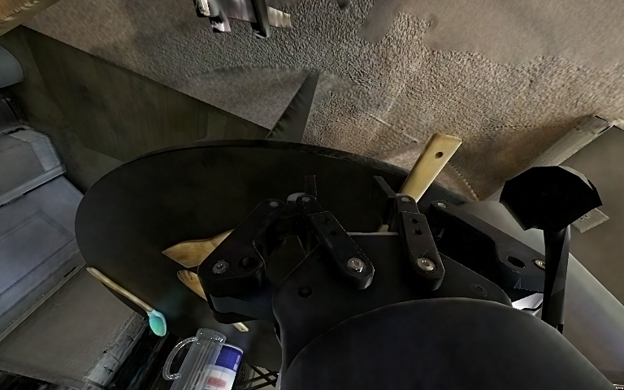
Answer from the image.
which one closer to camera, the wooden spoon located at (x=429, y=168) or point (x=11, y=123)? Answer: Should be the wooden spoon located at (x=429, y=168).
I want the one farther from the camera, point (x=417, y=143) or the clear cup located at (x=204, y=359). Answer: Looks like point (x=417, y=143).
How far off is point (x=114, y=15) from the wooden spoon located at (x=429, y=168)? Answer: The distance is about 126.9 centimetres.
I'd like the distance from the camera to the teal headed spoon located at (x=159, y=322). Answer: I'd estimate 65.4 centimetres.
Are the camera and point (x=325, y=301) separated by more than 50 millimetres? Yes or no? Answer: Yes
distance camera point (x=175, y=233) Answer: Somewhere near 36.3 centimetres.
